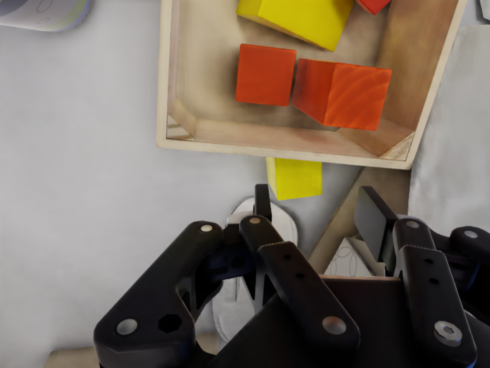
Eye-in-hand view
Could you tell me the width of the red block at (x=320, y=81)? I need it in m. Number only.
0.03

